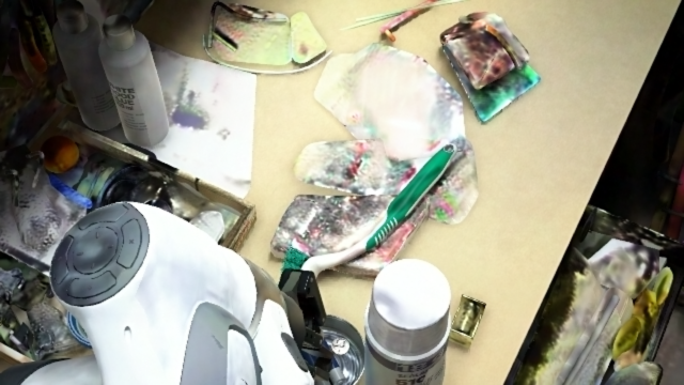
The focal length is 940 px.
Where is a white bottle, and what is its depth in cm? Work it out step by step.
Position in the image: (148, 98)
Edges: (113, 96), (159, 81)
Span in pixels = sqrt((159 - 113)**2 + (96 - 81)**2) = 48 px
Physical span ~ 5.1 cm
Depth = focal length * physical span / span in pixels = 940 * 5.1 / 48 = 99.9 cm
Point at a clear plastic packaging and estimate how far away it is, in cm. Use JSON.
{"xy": [264, 33], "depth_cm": 115.2}
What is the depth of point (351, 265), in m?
0.97
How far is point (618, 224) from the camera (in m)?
1.23
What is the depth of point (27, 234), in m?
0.94
